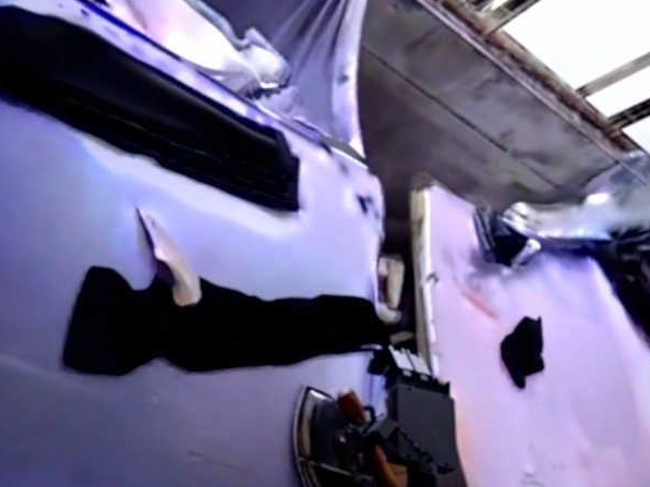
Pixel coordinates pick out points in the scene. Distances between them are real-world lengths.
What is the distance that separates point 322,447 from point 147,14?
83.1 cm

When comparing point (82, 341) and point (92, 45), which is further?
point (92, 45)

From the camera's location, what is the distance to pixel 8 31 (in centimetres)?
96.1

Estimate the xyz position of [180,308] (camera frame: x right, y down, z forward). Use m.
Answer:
(-0.228, 0.101, 1.023)

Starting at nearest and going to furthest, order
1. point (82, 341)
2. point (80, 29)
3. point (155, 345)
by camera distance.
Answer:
point (82, 341), point (155, 345), point (80, 29)

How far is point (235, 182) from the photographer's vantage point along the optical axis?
117.2 cm

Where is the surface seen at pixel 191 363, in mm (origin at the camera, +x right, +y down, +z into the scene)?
(-206, 182, 1007)

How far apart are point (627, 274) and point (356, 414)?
4.435ft

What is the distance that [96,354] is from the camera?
3.007ft

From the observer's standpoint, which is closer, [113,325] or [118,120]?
[113,325]

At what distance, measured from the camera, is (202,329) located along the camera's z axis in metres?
1.036

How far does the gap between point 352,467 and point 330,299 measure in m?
0.301

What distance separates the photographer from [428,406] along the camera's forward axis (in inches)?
37.31

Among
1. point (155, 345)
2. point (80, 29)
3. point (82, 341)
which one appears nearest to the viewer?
point (82, 341)

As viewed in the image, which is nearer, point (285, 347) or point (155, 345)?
point (155, 345)

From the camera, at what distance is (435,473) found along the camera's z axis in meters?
0.902

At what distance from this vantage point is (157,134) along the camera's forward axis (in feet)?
3.543

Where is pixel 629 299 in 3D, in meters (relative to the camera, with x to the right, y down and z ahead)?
(0.943, 0.169, 2.011)

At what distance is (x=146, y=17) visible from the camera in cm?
116.4

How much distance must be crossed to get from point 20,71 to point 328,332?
2.235 ft

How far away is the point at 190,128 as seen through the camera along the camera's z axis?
3.684 ft

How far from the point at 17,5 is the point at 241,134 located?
0.425m

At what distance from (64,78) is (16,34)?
97mm
